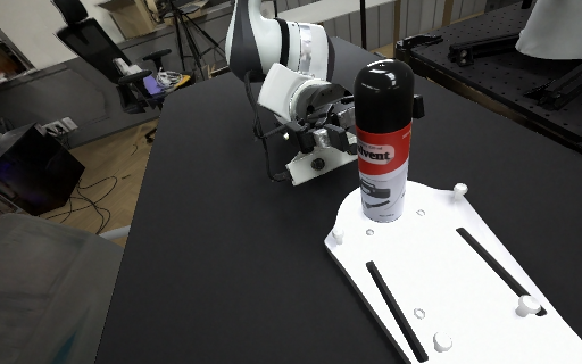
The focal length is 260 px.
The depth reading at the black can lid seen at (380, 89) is 20.8 centimetres.
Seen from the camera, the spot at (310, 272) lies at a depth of 32.4 centimetres.
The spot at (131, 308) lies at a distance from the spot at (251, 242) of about 18.1 centimetres.
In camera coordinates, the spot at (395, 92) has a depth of 20.7 centimetres.
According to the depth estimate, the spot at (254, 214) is 41.9 centimetres from the camera.
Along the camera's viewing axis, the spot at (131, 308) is 34.8 centimetres out.
